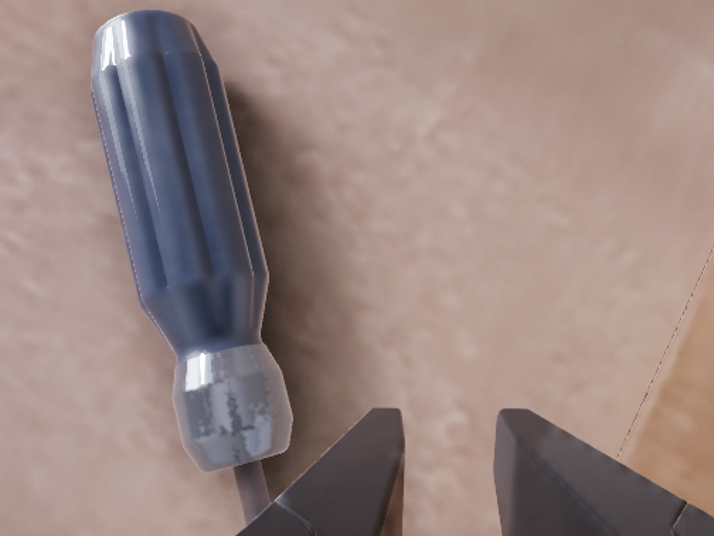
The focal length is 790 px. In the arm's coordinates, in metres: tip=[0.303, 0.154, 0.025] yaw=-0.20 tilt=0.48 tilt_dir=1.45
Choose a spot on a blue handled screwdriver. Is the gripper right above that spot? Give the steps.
Blue handled screwdriver: pixel (184, 153)
Spot straight below the gripper: (429, 436)
Offset right in the image ≈ -0.050 m
Offset up in the image ≈ 0.056 m
Image right, in the arm's axes = (cos(yaw), sin(yaw)) = (cos(-0.20), sin(-0.20)) = (0.980, -0.199)
Image up, in the arm's axes = (-sin(yaw), cos(yaw)) = (0.199, 0.980)
Move = offset right * image right + offset up * image up = -0.050 * (0.980, -0.199) + 0.056 * (0.199, 0.980) = (-0.038, 0.065) m
Goal = tip + move = (0.303, 0.154) + (-0.038, 0.065) = (0.265, 0.219) m
Length of the move = sqrt((-0.038)^2 + 0.065^2) = 0.075 m
Lined up (within 0.02 m)? 0.075 >= 0.02, so no
